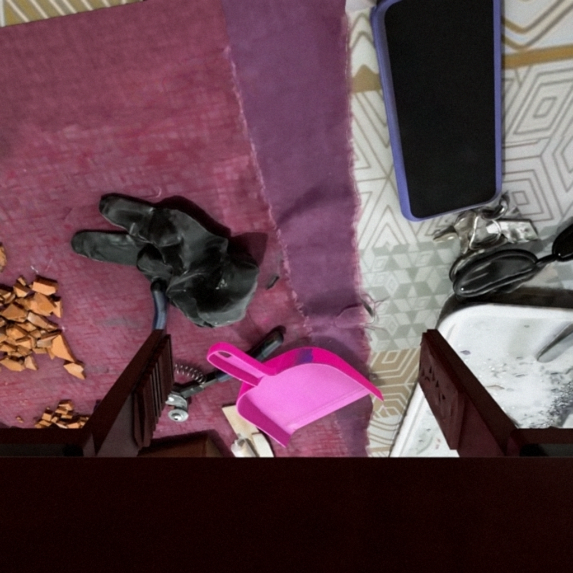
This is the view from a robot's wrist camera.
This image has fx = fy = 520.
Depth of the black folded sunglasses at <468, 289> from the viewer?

Looks like 0.460 m.

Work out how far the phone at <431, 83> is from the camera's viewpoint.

I'd estimate 0.349 m.

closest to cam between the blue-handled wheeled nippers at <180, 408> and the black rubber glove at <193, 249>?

The nearer one is the black rubber glove.

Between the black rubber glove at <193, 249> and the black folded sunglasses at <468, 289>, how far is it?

About 0.240 m, straight-line.

